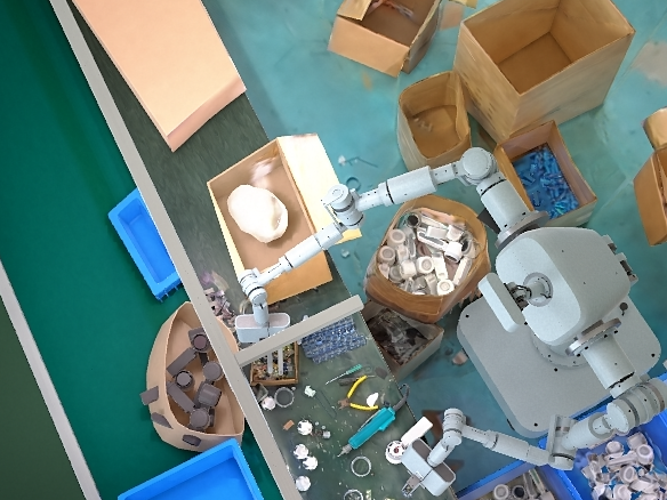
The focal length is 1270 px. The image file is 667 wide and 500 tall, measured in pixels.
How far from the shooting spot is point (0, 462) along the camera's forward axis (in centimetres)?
384.6

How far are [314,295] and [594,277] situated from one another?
0.980 m

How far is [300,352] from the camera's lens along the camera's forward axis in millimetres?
3923

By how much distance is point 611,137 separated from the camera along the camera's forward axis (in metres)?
4.901

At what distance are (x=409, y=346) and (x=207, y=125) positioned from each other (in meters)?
1.117

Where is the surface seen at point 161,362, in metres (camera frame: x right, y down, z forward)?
(-0.517, 0.339, 3.817)

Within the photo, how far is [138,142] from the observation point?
4.151 m

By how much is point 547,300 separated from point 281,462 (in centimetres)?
94.5

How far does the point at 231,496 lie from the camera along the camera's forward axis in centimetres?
380.8

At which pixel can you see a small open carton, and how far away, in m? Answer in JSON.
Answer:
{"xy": [388, 38], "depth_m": 4.830}

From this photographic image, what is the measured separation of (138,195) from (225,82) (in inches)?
18.02

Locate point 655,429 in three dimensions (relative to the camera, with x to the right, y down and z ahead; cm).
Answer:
(112.3, 62.8, 444.3)

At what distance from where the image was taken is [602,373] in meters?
3.297

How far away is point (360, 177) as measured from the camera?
4.881m

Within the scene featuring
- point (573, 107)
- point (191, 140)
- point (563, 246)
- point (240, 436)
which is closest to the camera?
point (563, 246)

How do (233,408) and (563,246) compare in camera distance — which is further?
(233,408)

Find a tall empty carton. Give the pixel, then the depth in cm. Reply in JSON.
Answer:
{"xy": [516, 81], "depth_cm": 497.7}

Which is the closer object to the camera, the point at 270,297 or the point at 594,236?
the point at 594,236

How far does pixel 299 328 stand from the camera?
9.296ft
